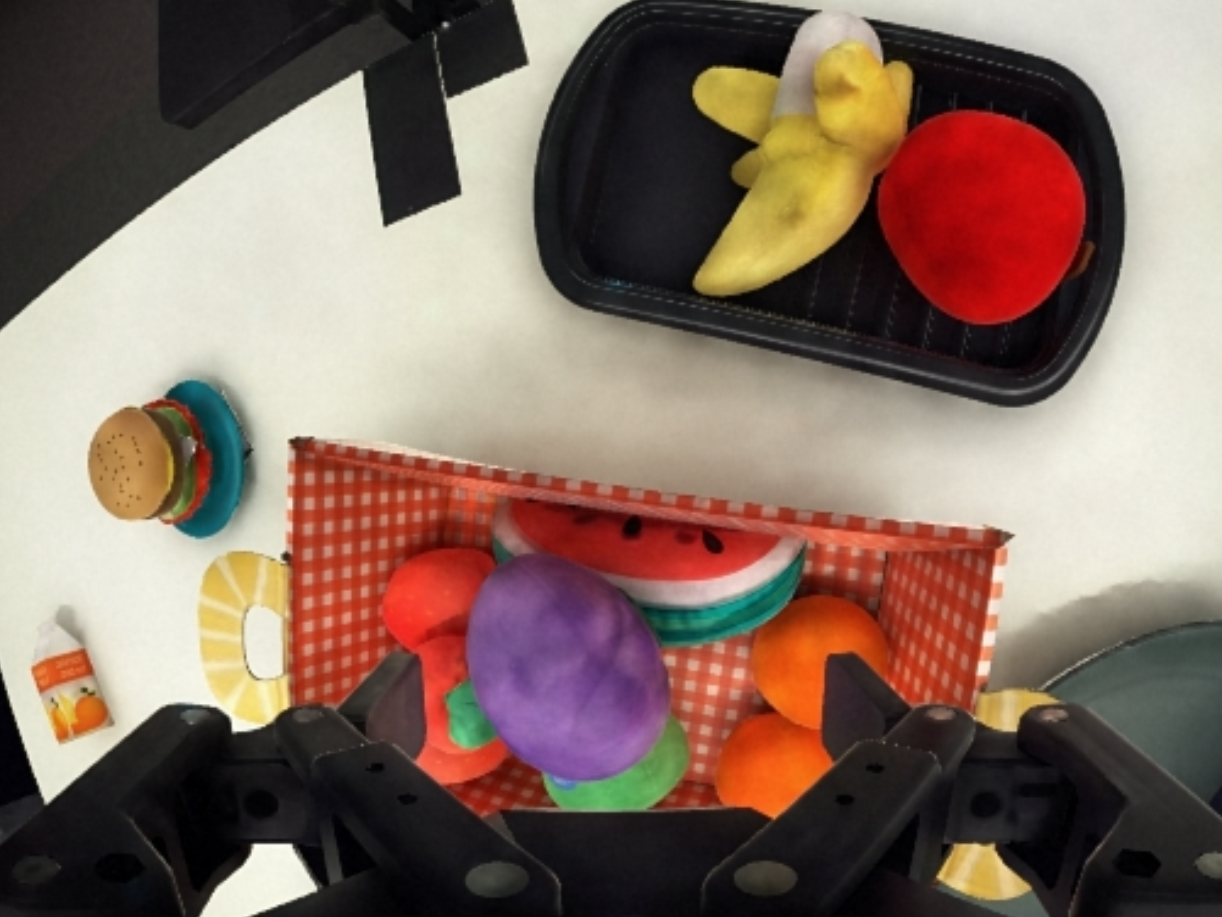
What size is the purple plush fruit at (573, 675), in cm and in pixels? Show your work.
Actual span ≈ 7.9 cm
Edge pixels: (470, 607), (660, 733)
Span in the image = √((660 - 470)² + (733 - 607)²) = 228 px
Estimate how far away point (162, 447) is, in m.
0.360
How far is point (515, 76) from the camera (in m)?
0.351
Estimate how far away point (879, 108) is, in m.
0.234
